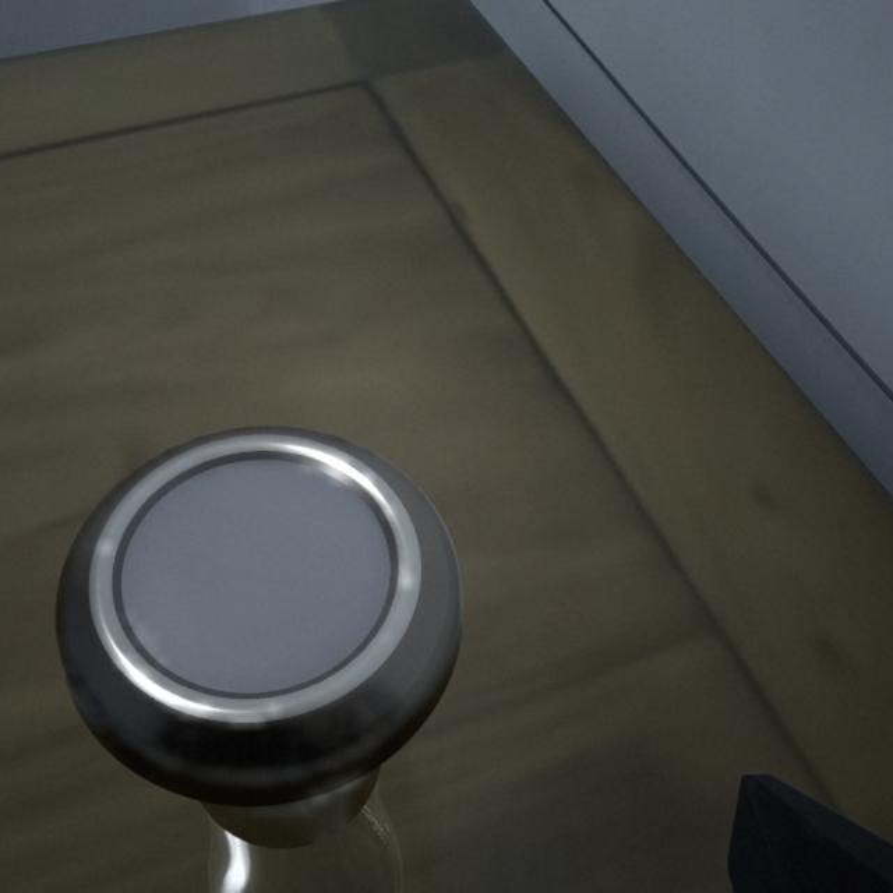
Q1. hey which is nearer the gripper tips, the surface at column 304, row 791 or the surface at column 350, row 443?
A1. the surface at column 304, row 791

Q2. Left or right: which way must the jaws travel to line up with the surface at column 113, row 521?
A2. left

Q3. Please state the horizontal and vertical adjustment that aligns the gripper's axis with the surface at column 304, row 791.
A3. 5 millimetres to the left, 12 millimetres down

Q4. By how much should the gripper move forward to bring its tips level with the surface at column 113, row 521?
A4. 50 millimetres

